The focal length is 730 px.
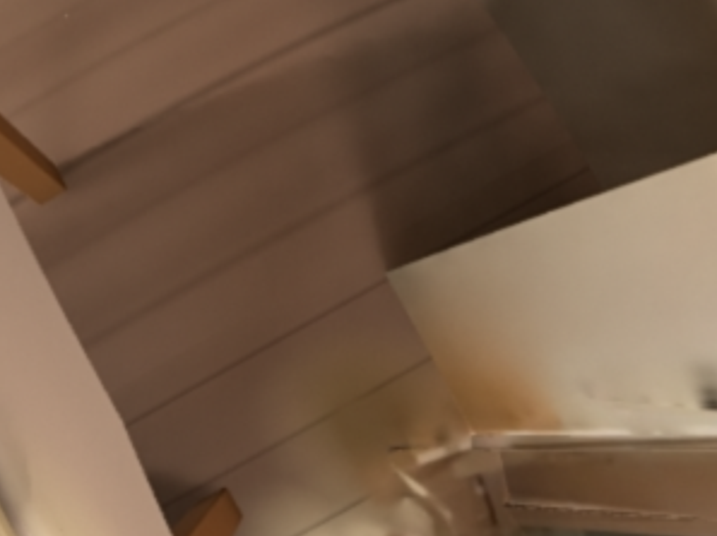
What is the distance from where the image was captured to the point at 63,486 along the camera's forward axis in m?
0.26

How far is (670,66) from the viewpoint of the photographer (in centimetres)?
86.7

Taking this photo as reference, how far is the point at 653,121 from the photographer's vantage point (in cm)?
96.5

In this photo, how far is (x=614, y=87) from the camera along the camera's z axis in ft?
3.32

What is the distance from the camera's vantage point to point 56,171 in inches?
43.52

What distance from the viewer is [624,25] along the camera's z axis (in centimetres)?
90.9

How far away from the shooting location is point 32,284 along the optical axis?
1.245ft
